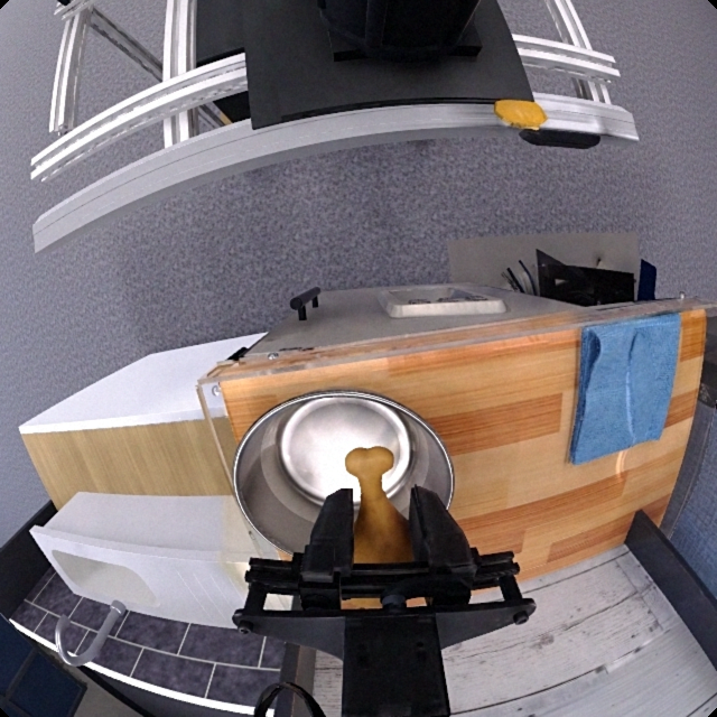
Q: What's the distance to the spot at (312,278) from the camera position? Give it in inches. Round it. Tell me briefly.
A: Somewhere near 30 inches.
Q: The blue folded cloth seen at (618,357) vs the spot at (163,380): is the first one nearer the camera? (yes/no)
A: yes
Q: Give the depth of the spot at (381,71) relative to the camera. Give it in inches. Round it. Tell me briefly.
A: Close to 6 inches.
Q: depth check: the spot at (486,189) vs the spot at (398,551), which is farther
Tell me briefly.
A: The spot at (486,189), I'd say.
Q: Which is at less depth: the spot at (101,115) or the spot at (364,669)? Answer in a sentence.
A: It looks like the spot at (364,669) is nearer.
